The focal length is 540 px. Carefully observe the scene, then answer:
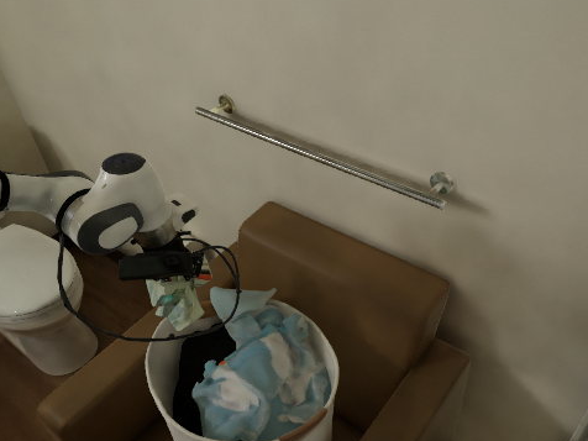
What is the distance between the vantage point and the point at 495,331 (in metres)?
1.24

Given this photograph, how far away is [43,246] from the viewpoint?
2057 millimetres

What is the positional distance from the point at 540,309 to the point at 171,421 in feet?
2.63

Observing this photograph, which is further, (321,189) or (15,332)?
(15,332)

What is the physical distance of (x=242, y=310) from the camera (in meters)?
1.28

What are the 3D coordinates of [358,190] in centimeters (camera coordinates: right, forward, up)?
(15.5, 128.1, 7.0)

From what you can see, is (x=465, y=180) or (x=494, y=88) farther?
(x=465, y=180)

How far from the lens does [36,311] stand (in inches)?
72.61

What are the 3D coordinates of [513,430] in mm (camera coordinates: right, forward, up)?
(599, 1411, -574)

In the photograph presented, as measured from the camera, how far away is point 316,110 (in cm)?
122.5

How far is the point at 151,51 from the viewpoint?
1504mm

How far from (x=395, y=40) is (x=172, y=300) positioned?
2.251ft

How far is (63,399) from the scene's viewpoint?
126.1 cm

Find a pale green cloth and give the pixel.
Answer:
[178, 304]

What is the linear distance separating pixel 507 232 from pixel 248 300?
0.61m

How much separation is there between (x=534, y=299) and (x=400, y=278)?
0.976 ft

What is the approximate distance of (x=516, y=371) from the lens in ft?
4.17

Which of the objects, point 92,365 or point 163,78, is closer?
point 92,365
